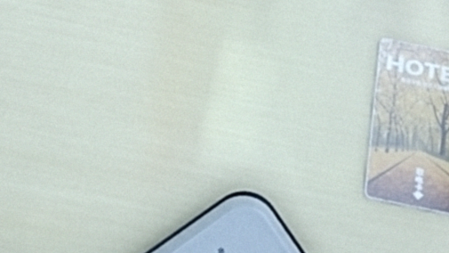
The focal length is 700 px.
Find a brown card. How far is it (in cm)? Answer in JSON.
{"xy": [404, 101], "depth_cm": 36.5}
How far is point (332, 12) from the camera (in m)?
0.378
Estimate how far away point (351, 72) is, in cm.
36.9
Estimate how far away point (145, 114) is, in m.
0.355
